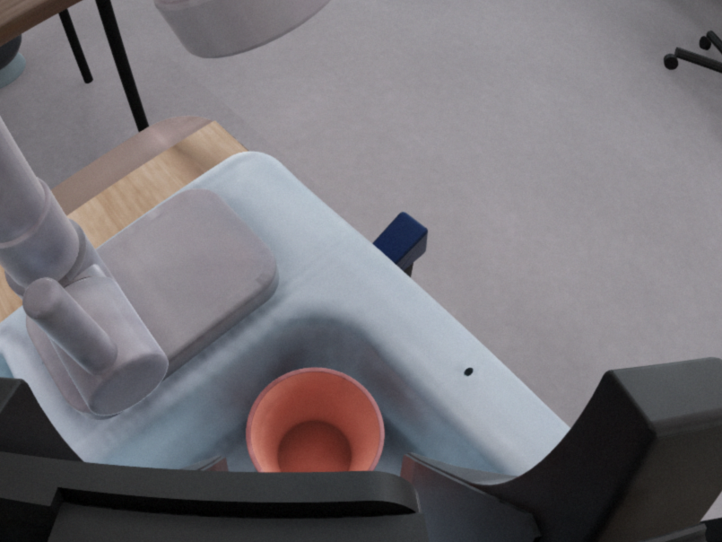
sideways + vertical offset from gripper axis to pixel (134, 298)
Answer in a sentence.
Move 6.0 centimeters left and 3.8 centimeters up to align with pixel (134, 298).
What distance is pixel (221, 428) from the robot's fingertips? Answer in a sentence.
I estimate 5.7 centimeters.
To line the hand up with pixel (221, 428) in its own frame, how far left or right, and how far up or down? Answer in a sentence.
To line the gripper up with pixel (221, 428) in its own frame, it should move 3.6 centimeters left and 2.2 centimeters down.
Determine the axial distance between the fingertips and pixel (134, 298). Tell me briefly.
3.9 centimeters along the approach axis.
